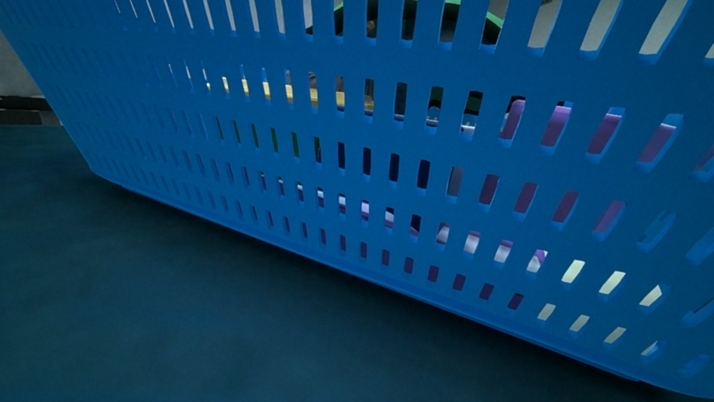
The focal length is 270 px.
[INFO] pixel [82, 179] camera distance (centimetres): 17.1
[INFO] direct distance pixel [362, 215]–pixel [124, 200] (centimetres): 14.6
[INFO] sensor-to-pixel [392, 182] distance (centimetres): 7.4
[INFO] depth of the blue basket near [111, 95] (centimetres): 10.8
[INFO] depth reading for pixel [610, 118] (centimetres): 8.4
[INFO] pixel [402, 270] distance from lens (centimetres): 8.7
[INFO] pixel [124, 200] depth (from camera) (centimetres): 15.1
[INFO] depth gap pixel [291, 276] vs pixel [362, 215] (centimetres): 2.2
